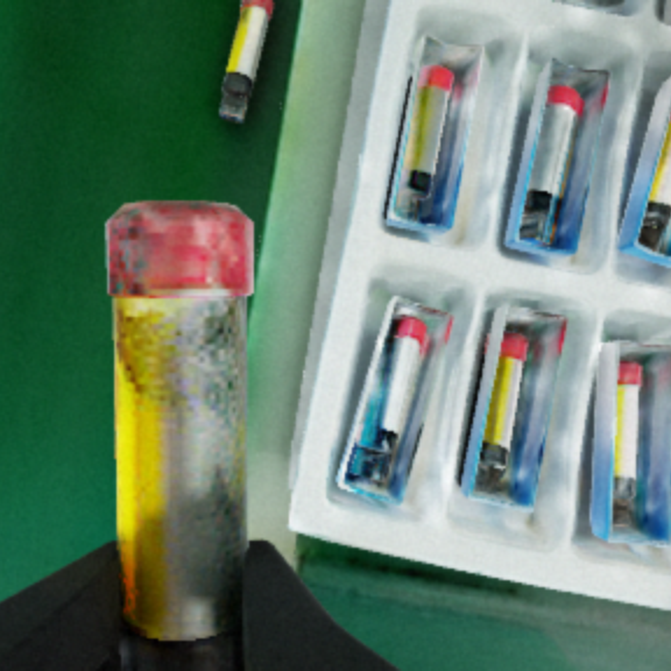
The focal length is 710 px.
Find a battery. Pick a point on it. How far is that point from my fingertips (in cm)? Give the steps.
Where the fingertips would meet: at (191, 582), depth ~ 9.3 cm
Battery: at (182, 432), depth ~ 7.6 cm
Ahead = object depth - fingertip depth = 7.6 - 9.3 = -1.7 cm
Right of the fingertips ~ 0.1 cm
Down from the fingertips ~ -2.2 cm
Total distance = sqrt(ahead**2 + right**2 + down**2) = sqrt((-1.7)**2 + 0.1**2 + (-2.2)**2) = 2.8 cm
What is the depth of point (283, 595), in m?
0.065
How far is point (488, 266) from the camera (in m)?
0.288
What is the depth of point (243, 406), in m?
0.081
